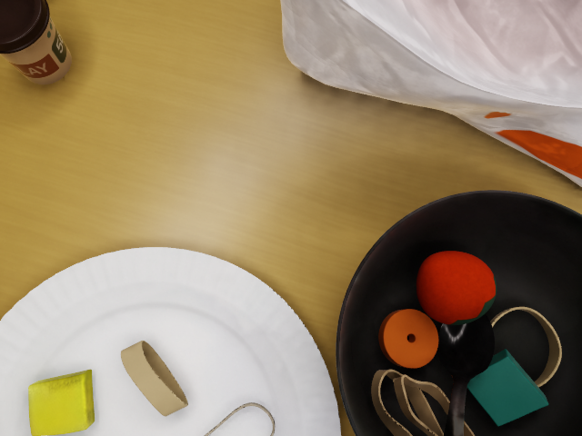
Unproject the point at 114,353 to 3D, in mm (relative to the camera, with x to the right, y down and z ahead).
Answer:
(-111, 85, 294)

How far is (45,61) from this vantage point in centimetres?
32.3

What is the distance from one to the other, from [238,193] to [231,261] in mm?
48

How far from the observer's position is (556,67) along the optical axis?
0.32 m

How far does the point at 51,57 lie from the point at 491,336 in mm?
342

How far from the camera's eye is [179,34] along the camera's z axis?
0.36 metres

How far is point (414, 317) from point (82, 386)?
20.2 centimetres

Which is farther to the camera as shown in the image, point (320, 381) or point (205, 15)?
point (205, 15)

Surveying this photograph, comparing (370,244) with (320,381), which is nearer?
(320,381)

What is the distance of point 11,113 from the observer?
340mm

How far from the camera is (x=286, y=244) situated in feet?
1.03

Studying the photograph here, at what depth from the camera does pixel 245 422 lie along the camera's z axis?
283mm

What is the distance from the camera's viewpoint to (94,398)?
0.943 ft

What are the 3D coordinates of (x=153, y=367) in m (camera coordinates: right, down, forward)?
(-0.085, 0.092, 0.289)

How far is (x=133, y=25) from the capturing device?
1.177 feet

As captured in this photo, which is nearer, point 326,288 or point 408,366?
point 408,366

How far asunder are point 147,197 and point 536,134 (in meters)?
0.26
